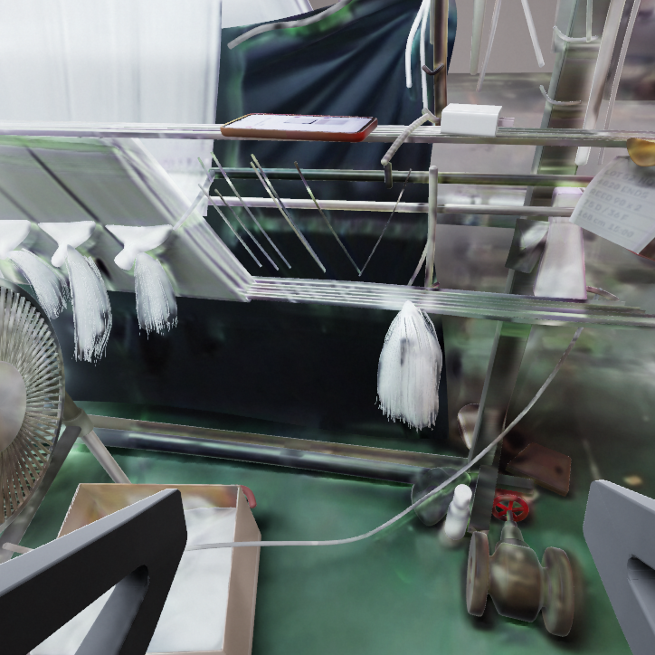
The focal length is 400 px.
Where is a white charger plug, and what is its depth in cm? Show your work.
Location: (488, 124)
Edges: (441, 118), (513, 122)
Size in the image = √((513 − 441)² + (122 − 118)²) = 72 px
Physical size ≈ 7.5 cm
Depth = focal length × physical size ÷ size in the image = 400 × 7.5 ÷ 72 = 41.7 cm
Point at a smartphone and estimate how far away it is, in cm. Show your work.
Location: (310, 131)
Edges: (222, 124), (374, 130)
Size in the image = √((374 − 222)² + (130 − 124)²) = 152 px
Physical size ≈ 17.3 cm
Depth = focal length × physical size ÷ size in the image = 400 × 17.3 ÷ 152 = 45.5 cm
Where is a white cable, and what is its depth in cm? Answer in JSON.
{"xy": [285, 542], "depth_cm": 78.9}
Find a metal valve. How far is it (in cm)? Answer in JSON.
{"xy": [498, 572], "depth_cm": 82.6}
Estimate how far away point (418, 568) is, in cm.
94.7
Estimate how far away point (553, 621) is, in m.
0.788
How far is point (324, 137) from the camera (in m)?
0.415
